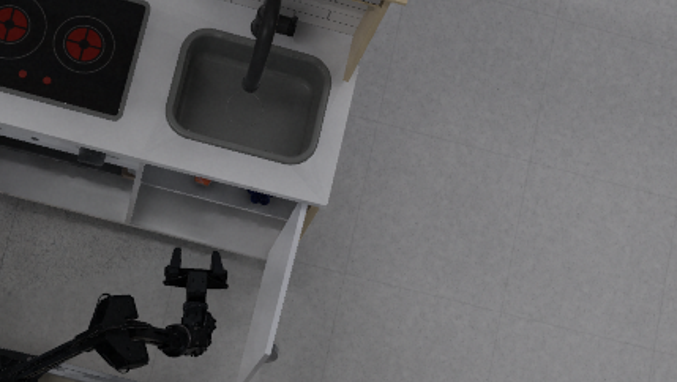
When the spot at pixel column 472, row 24 and the white cabinet door near column 269, row 291 are compared by distance to the camera, the closer is the white cabinet door near column 269, row 291.
The spot at pixel column 175, row 86 appears at a camera distance of 2.8m.
The spot at pixel column 554, row 355 lies at a distance from the white cabinet door near column 269, row 291 of about 0.7m.
The range from the camera to the spot at pixel column 559, row 106 is 3.6m.
In camera coordinates, the spot at pixel column 19, row 265 has a depth of 3.3m.
The camera depth at the spot at pixel column 2, row 215 is 3.3m.
Taking depth into account, the spot at pixel column 19, row 265 and the spot at pixel column 2, row 215 are 0.1m apart.
